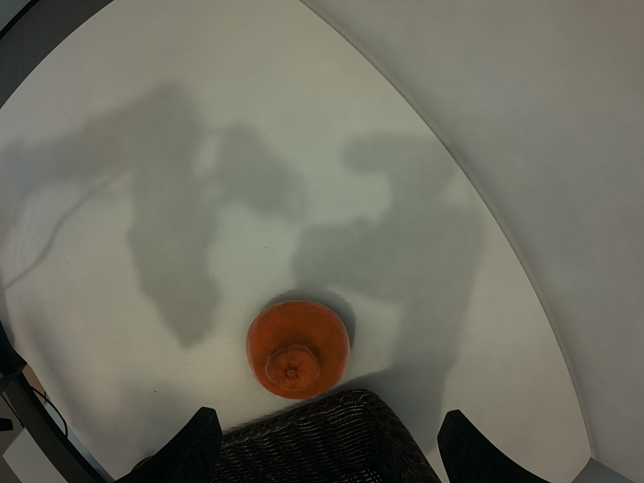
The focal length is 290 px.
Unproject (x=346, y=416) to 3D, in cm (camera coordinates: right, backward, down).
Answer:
(2.3, -23.7, 16.4)

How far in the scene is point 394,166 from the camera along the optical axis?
277 mm

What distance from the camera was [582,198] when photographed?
172 mm

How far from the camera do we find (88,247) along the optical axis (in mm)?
243

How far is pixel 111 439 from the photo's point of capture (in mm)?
225

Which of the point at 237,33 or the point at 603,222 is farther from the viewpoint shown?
the point at 237,33

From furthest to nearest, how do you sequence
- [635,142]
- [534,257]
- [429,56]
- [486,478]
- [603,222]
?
1. [534,257]
2. [429,56]
3. [603,222]
4. [635,142]
5. [486,478]

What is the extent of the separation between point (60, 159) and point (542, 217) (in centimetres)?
54.6

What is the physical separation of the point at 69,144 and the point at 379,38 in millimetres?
386

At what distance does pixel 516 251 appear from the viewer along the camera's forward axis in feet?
0.98

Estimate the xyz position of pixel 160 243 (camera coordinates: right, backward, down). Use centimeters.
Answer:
(-15.6, -25.1, 0.2)

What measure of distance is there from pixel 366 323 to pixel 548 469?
1.490 feet

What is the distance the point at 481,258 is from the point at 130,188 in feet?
1.24

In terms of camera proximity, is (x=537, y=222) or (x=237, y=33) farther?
(x=237, y=33)

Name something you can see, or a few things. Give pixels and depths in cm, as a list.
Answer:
- dark brown woven basket (407,466): 16.6 cm
- orange (314,350): 20.0 cm

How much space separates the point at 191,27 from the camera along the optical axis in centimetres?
27.1

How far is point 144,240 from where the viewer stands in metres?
0.25

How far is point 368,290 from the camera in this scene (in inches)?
10.44
